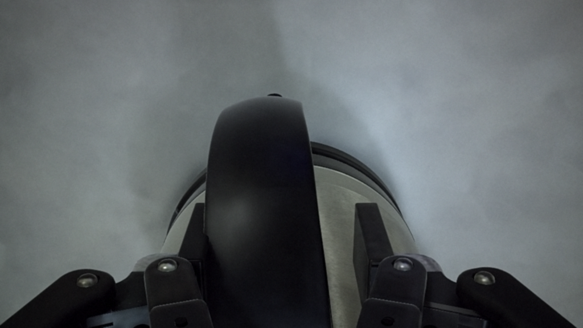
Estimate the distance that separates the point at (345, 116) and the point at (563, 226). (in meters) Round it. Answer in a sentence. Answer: My estimate is 0.17 metres.
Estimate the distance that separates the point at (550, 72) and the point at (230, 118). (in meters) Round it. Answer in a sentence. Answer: My estimate is 0.24 metres.
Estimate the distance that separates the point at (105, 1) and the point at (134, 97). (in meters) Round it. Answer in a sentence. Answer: My estimate is 0.06 metres.
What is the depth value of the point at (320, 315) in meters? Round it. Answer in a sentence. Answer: The point at (320, 315) sits about 0.16 metres away.
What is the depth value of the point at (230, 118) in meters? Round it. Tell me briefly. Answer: 0.20 metres, roughly.
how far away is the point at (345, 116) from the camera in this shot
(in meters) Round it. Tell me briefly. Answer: Approximately 0.37 metres.
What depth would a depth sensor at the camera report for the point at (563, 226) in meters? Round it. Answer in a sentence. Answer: It's 0.39 metres away.
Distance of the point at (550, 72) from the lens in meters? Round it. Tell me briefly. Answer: Somewhere near 0.36 metres.
